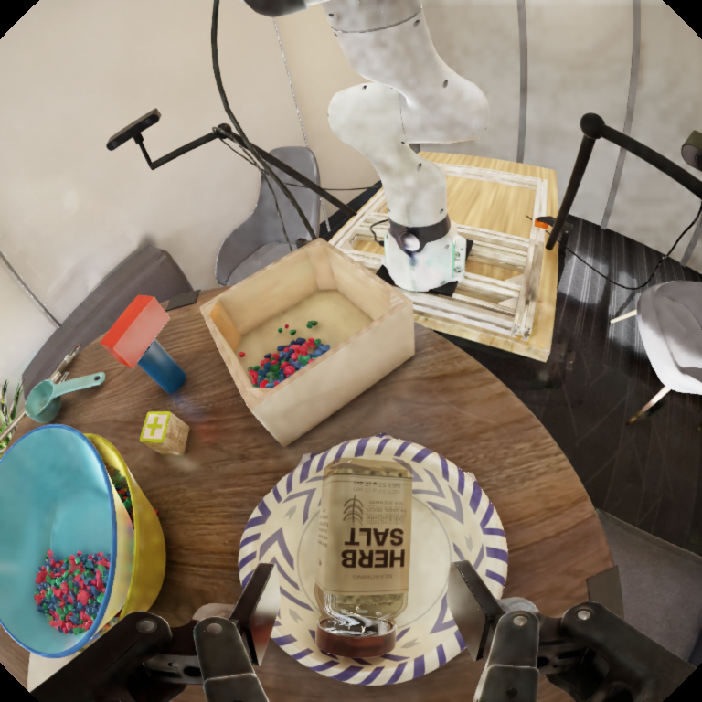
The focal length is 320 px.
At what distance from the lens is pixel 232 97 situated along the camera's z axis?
1.240 m

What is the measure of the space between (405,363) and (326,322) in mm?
85

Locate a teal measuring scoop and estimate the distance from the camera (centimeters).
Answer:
(45, 402), 31.0 centimeters

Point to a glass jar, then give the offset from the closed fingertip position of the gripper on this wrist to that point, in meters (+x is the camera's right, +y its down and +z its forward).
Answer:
(380,581), offset (0.009, 0.019, 0.019)

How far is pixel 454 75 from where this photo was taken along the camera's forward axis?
0.311 m

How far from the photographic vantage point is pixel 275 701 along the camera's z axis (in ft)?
0.385

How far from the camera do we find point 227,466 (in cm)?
23.6

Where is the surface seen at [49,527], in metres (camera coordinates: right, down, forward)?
(-0.269, 0.158, 0.167)

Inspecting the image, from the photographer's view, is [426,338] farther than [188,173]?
No

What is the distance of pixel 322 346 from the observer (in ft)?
0.893

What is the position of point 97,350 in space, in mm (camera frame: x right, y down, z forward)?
(-368, -1, 369)

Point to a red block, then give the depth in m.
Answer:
[121,339], 0.222 m

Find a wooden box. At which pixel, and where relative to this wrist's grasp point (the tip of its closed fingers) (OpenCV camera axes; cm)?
(370,334), offset (0.8, -10.1, 11.0)

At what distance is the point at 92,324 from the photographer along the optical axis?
1.025m

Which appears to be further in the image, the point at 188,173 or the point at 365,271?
the point at 188,173

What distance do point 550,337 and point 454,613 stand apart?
1.920 feet

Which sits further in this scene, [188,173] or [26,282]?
[188,173]

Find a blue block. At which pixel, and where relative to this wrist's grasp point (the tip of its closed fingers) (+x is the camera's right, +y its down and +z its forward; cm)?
(174, 375), offset (-17.8, -6.6, 17.7)

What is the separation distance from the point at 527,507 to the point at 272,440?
0.644 feet

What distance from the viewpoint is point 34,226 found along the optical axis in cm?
78.0

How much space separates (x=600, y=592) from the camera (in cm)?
12.3

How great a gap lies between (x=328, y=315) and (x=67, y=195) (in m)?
1.404

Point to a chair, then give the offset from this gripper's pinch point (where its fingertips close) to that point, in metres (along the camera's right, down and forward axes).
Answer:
(677, 345), offset (1.415, -0.115, 0.785)
